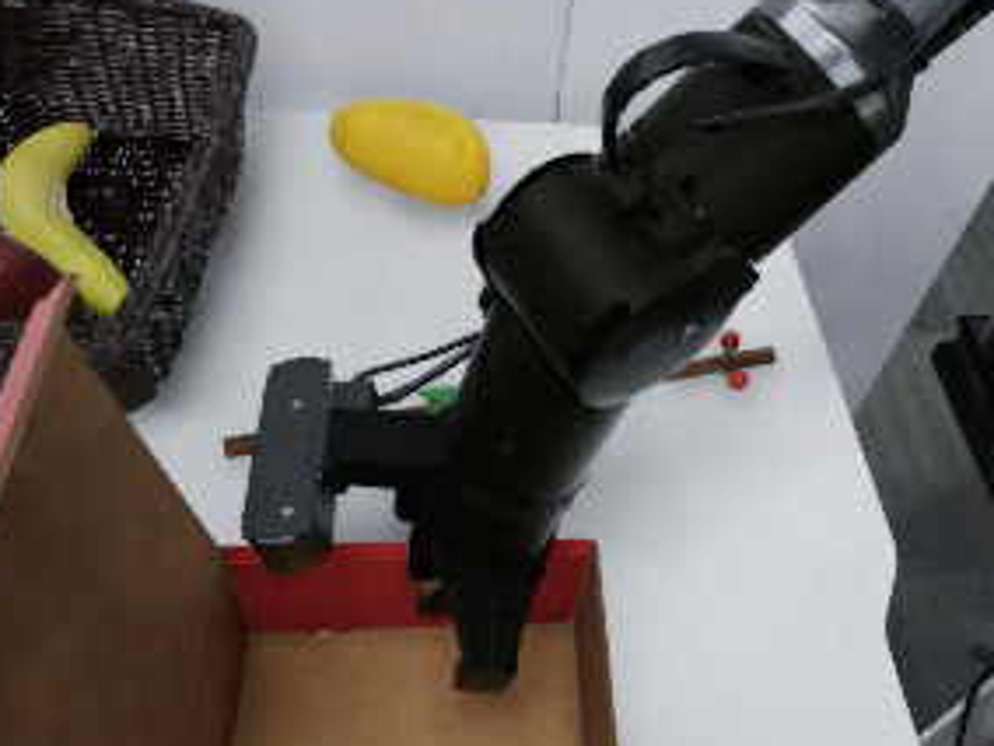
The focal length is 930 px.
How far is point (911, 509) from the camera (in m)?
1.476
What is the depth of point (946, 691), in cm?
128.8
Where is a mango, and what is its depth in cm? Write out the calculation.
Position in the image: (390, 152)
Edges: (329, 119), (489, 173)
Span in pixels = sqrt((489 - 329)^2 + (173 - 119)^2) = 169 px
Real span ≈ 11.8 cm
Depth = focal length * real span / span in pixels = 930 * 11.8 / 169 = 64.9 cm
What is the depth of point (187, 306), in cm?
53.2
